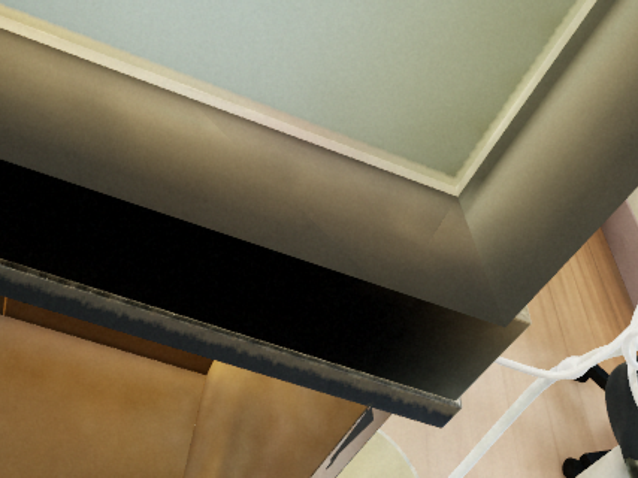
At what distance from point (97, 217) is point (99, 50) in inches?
3.60

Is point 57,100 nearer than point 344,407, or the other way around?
point 57,100

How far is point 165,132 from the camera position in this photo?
28.7cm

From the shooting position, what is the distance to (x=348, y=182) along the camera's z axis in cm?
30.1

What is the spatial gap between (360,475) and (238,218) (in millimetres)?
813

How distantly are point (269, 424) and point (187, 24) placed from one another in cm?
47.4

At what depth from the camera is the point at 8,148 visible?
298 mm

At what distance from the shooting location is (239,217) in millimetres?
318

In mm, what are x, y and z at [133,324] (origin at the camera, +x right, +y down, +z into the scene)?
(-108, 50, 380)

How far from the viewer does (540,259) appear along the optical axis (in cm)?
32.5

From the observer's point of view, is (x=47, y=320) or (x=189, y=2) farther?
(x=47, y=320)

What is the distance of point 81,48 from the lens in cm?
27.0

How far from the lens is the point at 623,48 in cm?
25.2

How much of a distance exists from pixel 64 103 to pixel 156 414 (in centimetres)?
99.3

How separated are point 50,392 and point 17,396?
5.3 centimetres

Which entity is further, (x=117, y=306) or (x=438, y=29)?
(x=117, y=306)

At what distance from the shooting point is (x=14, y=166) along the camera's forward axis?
312mm

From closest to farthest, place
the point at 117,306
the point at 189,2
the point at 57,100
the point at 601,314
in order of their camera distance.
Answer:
the point at 189,2 < the point at 57,100 < the point at 117,306 < the point at 601,314

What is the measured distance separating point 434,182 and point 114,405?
1.007 metres

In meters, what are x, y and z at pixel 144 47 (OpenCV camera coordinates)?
(-0.073, -0.080, 0.270)

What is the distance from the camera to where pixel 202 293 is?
14.25 inches

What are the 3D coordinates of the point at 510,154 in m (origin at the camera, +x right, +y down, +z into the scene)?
(0.083, -0.036, 0.286)

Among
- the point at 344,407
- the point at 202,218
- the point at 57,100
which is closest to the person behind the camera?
the point at 57,100
